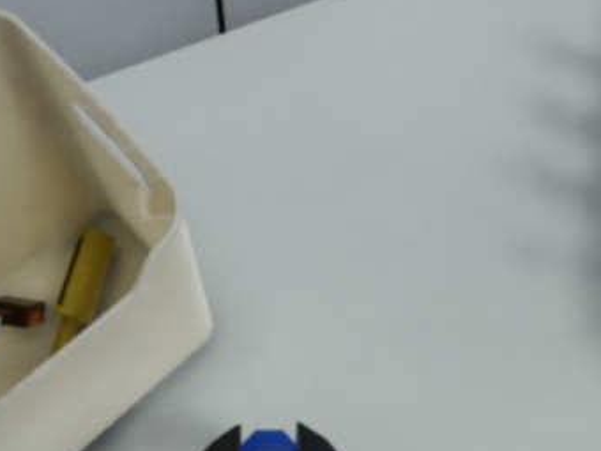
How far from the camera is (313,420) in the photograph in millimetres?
211

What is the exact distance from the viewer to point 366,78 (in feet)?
0.967

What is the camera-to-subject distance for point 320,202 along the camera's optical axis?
25.8 centimetres

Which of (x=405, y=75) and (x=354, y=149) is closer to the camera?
(x=354, y=149)

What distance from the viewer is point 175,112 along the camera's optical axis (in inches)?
10.88

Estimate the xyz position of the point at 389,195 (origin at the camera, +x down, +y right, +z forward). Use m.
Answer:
(-0.015, 0.046, 0.262)

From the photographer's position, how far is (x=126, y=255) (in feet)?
0.775

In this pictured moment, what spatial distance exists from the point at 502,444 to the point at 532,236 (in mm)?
104

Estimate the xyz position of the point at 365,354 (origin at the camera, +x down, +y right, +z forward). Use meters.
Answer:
(0.060, 0.029, 0.225)

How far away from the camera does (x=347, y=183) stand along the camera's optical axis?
264 millimetres

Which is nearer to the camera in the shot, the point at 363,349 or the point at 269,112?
the point at 363,349

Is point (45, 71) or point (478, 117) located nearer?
point (45, 71)

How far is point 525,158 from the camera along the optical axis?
27.7 cm

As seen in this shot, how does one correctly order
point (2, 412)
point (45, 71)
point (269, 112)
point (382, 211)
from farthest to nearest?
point (269, 112) → point (382, 211) → point (45, 71) → point (2, 412)

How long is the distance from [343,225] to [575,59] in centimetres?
18.1

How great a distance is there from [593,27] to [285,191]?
0.222 m

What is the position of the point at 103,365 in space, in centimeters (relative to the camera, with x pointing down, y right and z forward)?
(4.2, -5.9, 13.9)

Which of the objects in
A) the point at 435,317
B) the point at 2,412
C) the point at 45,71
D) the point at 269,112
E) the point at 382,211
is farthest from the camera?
the point at 269,112

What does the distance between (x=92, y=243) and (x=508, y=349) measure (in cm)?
19.9

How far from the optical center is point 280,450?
3.39 inches

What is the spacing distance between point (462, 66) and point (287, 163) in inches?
4.90

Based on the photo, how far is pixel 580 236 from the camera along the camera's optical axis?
0.259 m

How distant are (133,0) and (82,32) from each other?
3.3cm
